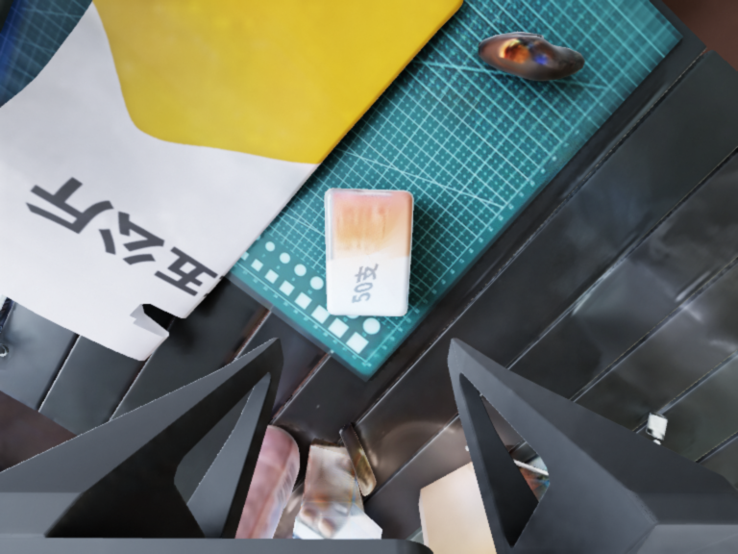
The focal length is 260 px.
(1) I'm checking: the white orange box at [371, 282] further than 20 centimeters from the camera? Return a boolean.
Solution: False
(2) Guess how far the thin dark brown bar at [347, 436] is from the lens.
Solution: 21.2 centimeters
(3) Point [702, 473] and point [465, 279]: which is further from the camera?
Solution: Point [465, 279]
(4) Does point [138, 553] appear closer to the camera than the flat brownish block at [330, 465] in this picture? Return a boolean.
Solution: True
(5) whats closer to the camera point [563, 74] or point [180, 361]
Solution: Point [563, 74]
(6) Compute the depth of point [433, 453] in camera coordinates.
Solution: 22.2 centimeters
(7) From this vantage point, how far off is point [649, 410]?
Solution: 20.1 centimeters
(8) what is distance between the white orange box at [371, 282] and point [563, 74]
Solution: 15.5 centimeters
